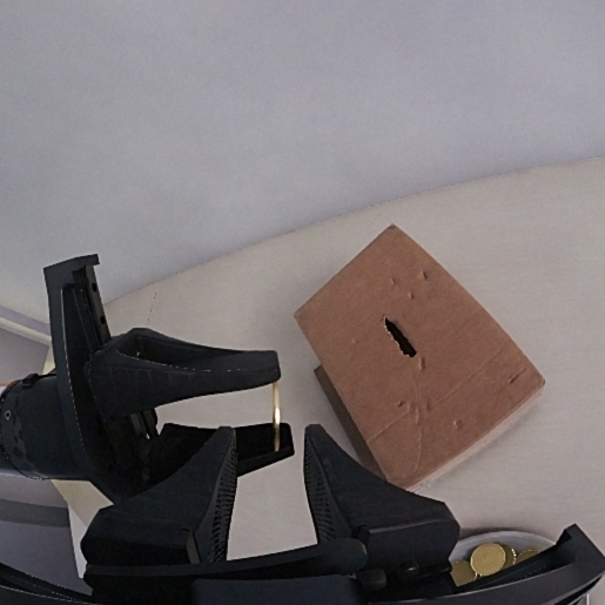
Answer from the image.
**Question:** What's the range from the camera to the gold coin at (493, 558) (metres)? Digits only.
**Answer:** 0.200

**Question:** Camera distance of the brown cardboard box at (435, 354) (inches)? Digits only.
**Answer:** 9.0

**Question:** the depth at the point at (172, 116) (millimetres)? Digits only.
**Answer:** 326

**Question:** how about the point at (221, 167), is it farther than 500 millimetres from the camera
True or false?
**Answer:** False.

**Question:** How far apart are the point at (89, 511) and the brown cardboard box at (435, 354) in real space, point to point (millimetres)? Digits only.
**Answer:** 914

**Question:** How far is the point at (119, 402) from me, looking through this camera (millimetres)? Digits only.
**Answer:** 107

